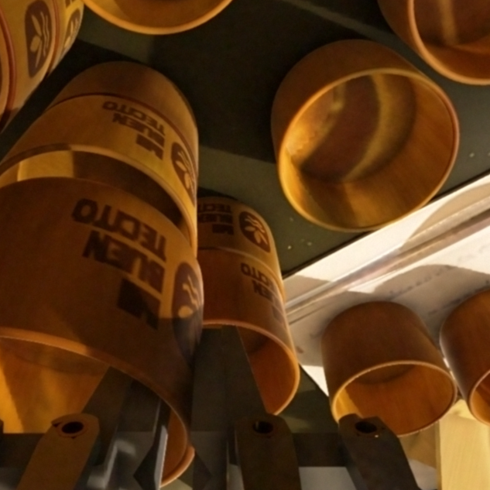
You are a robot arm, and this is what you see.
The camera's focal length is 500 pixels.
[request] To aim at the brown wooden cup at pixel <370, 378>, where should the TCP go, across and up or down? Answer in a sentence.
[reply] To aim the arm at the brown wooden cup at pixel <370, 378>, jog it 13.3 cm to the right and 11.7 cm down.
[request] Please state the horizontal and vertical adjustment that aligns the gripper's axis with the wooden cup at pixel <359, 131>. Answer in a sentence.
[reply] Getting the TCP in line with the wooden cup at pixel <359, 131> takes 9.1 cm to the right and 7.0 cm up.
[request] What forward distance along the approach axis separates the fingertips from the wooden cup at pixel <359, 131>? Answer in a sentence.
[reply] The along-axis distance from the fingertips to the wooden cup at pixel <359, 131> works out to 14.5 cm.
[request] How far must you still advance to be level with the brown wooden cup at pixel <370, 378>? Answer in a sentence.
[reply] For the fingertips to be even with the brown wooden cup at pixel <370, 378>, the arm must advance 21.2 cm.
